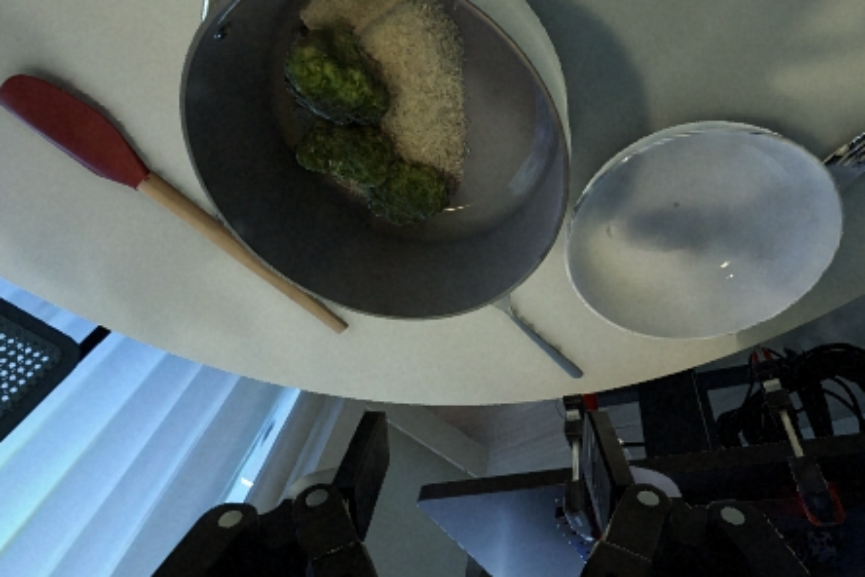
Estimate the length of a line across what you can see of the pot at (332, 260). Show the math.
Real size ≈ 17.4 cm
Edge pixels: (181, 76), (545, 33)
Size in the image = sqrt((545 - 181)^2 + (76 - 33)^2) = 367 px
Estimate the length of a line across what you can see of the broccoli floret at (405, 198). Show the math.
Real size ≈ 5.0 cm
Edge pixels: (387, 218), (435, 167)
Size in the image = sqrt((435 - 387)^2 + (218 - 167)^2) = 70 px
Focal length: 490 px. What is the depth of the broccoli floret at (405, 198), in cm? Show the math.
Depth = focal length * real size / size in the image = 490 * 5.0 / 70 = 35.0 cm
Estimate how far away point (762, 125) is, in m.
0.332
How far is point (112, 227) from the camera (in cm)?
45.9
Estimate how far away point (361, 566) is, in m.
0.099
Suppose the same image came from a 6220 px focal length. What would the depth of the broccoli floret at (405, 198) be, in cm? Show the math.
Depth = focal length * real size / size in the image = 6220 * 5.0 / 70 = 444.3 cm
